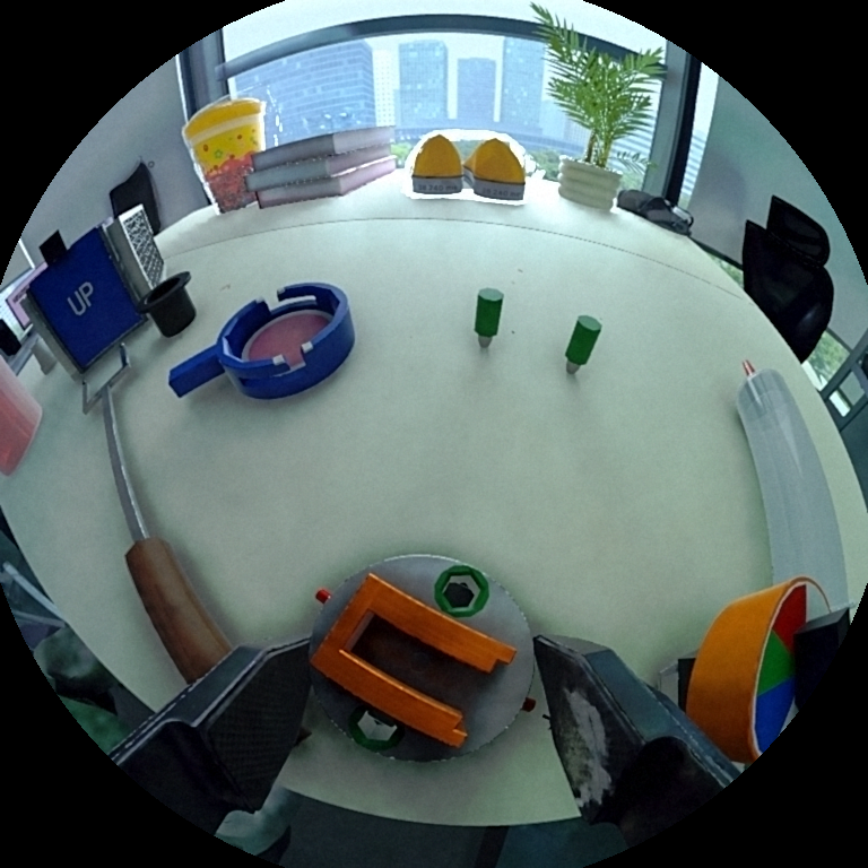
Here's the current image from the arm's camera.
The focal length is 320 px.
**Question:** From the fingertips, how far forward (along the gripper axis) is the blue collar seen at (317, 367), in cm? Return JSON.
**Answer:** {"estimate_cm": 5.1}

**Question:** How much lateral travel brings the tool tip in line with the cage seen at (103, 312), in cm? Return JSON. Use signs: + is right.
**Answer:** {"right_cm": -26.9}

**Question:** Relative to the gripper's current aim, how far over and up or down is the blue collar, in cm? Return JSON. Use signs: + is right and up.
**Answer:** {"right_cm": -4.7, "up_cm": 9.1}

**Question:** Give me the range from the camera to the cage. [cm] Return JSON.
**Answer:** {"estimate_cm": 14.2}

